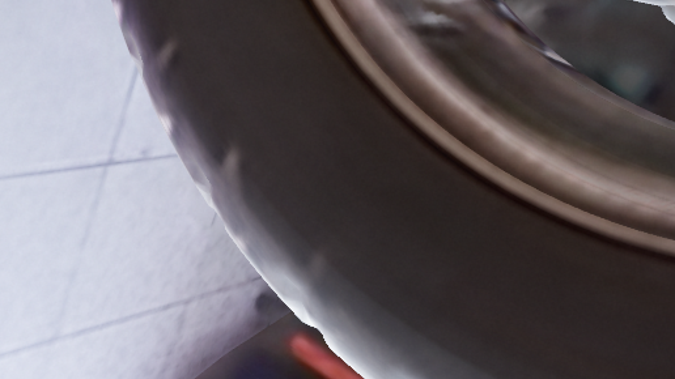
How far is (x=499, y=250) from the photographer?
0.818ft

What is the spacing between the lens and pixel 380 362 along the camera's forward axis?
0.27 meters

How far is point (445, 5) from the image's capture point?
0.29 metres

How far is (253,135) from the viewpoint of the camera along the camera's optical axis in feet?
0.91

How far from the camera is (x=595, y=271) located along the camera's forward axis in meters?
0.24

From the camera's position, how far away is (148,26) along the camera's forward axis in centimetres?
29.3

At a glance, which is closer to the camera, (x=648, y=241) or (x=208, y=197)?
(x=648, y=241)

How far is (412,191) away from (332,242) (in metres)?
0.02

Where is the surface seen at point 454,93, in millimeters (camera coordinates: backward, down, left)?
(-272, -24, -29)

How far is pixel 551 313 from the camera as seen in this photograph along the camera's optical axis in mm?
240

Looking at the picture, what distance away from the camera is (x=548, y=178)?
0.26 metres

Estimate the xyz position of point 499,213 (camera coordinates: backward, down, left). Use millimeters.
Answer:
(-253, 6, -37)

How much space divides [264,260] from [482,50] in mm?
78

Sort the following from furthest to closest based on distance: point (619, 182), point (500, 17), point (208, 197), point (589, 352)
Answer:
point (208, 197) > point (500, 17) > point (619, 182) > point (589, 352)

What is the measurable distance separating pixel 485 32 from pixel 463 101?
0.03 metres

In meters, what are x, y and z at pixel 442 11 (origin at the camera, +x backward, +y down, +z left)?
(-0.286, -0.047, -0.028)

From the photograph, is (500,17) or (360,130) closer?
(360,130)

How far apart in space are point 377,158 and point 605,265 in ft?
0.20

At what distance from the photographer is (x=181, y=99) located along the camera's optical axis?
0.949 feet

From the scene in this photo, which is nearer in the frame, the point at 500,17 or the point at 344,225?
the point at 344,225

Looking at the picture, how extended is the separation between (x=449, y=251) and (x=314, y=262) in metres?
0.04

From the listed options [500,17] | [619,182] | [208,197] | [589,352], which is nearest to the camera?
[589,352]
